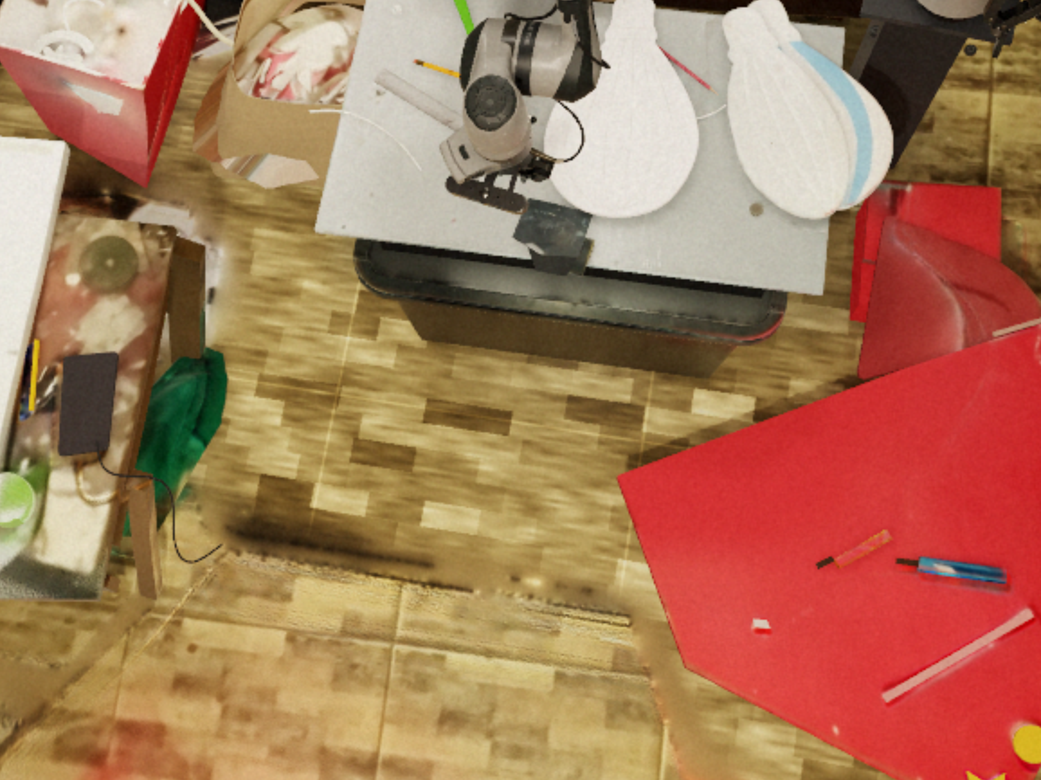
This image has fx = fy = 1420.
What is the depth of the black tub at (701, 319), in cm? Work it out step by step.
Real span ≈ 65.2 cm
Opposite edges: (365, 287), (768, 337)
Span in pixels = √((768 - 365)² + (337 - 287)²) = 406 px
Distance = focal length · real span / span in pixels = 1420 · 65.2 / 406 = 228.0 cm
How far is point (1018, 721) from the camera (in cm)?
235.6
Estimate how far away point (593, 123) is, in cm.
232.1
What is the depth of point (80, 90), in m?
2.69
